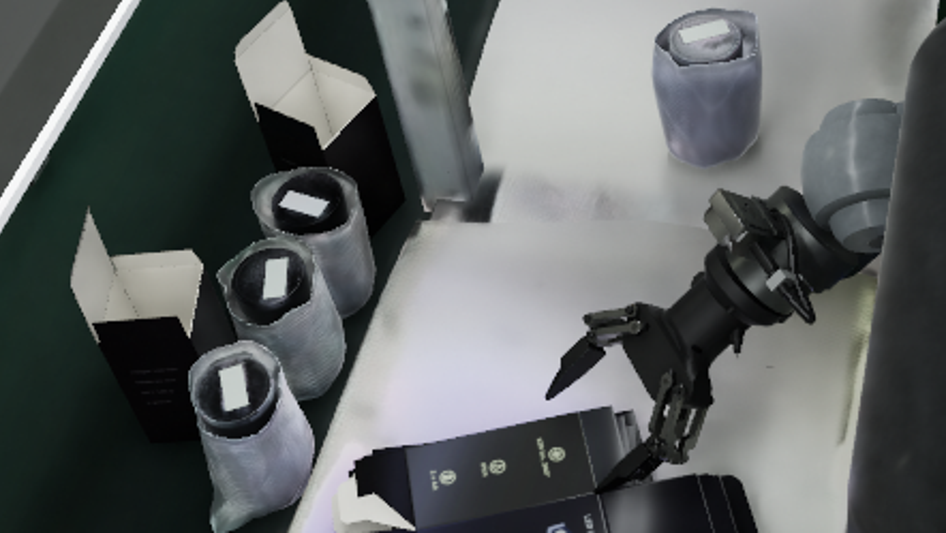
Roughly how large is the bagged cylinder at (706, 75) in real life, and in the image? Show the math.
Real size ≈ 14.2 cm
Edge pixels: (706, 9), (706, 168)
Size in pixels = 168 - 9 = 159 px
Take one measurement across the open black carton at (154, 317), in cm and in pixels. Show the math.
Real size ≈ 10.5 cm
Edge pixels: (98, 344), (213, 291)
Size in pixels = sqrt((213 - 98)^2 + (344 - 291)^2) = 127 px
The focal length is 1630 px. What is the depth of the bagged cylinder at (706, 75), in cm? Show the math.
Distance from the camera = focal length * real size / size in pixels = 1630 * 14.2 / 159 = 145.6 cm
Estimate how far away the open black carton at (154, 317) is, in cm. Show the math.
Distance from the camera = focal length * real size / size in pixels = 1630 * 10.5 / 127 = 134.8 cm
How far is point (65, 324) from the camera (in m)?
1.506
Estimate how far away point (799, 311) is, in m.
1.060
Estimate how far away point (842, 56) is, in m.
1.528
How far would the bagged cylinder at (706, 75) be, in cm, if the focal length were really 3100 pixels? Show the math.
Distance from the camera = focal length * real size / size in pixels = 3100 * 14.2 / 159 = 276.9 cm
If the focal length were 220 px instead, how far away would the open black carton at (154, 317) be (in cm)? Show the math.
Distance from the camera = focal length * real size / size in pixels = 220 * 10.5 / 127 = 18.2 cm
